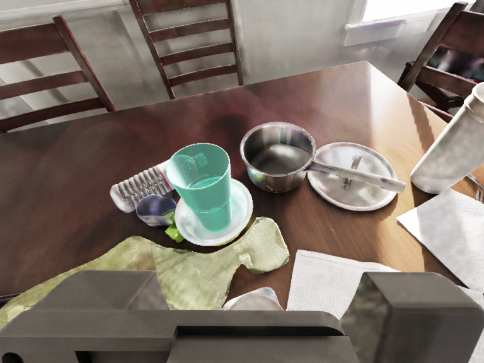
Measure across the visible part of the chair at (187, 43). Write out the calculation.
Real span ≈ 40.5 cm
Endpoints: (150, 50), (236, 36)
Span in the image = √((236 − 150)² + (50 − 36)²) = 87 px
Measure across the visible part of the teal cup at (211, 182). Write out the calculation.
Real span ≈ 8.3 cm
Endpoints: (184, 202), (230, 170)
Span in the image = √((230 − 184)² + (202 − 170)²) = 56 px
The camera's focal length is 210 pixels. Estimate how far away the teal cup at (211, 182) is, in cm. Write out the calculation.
Depth = focal length × real span ÷ span in the image = 210 × 8.3 ÷ 56 = 31.1 cm
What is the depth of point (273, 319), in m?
0.036
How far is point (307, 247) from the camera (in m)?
0.383
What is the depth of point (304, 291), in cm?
33.6
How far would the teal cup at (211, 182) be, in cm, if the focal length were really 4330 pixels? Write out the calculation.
Depth = focal length × real span ÷ span in the image = 4330 × 8.3 ÷ 56 = 641.8 cm
